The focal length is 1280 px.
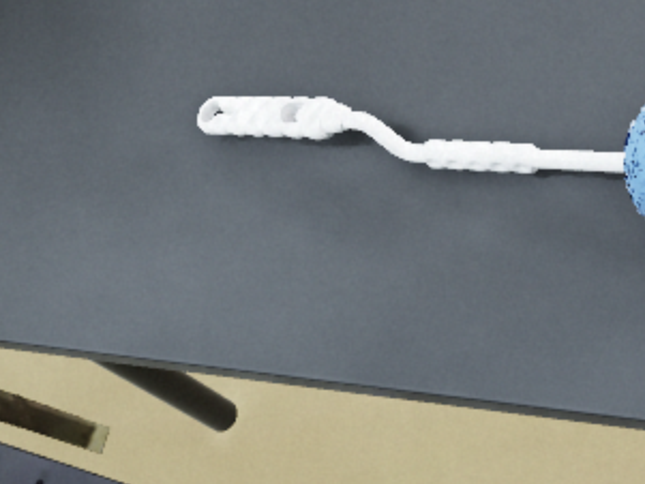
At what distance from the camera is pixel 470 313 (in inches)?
22.97

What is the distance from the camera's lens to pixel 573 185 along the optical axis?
1.912 feet

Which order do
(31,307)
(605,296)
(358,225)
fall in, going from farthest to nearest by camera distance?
(31,307) → (358,225) → (605,296)

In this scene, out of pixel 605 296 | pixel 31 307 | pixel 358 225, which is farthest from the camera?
pixel 31 307

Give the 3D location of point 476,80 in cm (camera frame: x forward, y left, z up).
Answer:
(63.0, -7.6, 8.0)

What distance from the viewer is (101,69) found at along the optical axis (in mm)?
763

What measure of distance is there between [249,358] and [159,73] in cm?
19.5

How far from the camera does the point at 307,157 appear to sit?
2.175 feet

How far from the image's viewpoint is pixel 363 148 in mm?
648

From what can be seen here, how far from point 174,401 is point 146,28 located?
68.9 centimetres

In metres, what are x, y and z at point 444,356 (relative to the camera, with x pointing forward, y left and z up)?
(0.582, -0.055, -0.052)

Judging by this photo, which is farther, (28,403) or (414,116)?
(28,403)

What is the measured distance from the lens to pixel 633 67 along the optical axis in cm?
59.1

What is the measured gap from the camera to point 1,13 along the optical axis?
82.8cm

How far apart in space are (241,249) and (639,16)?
229mm

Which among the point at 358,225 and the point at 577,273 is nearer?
the point at 577,273

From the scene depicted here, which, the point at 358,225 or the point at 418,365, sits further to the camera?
the point at 358,225

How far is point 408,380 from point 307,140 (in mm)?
149

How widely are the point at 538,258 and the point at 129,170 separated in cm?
25.5

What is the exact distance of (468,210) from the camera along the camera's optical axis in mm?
604

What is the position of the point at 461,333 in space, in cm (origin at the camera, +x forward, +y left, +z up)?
(58.2, -6.3, -4.1)

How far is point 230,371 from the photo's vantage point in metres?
0.640

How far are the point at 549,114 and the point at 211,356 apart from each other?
0.673ft
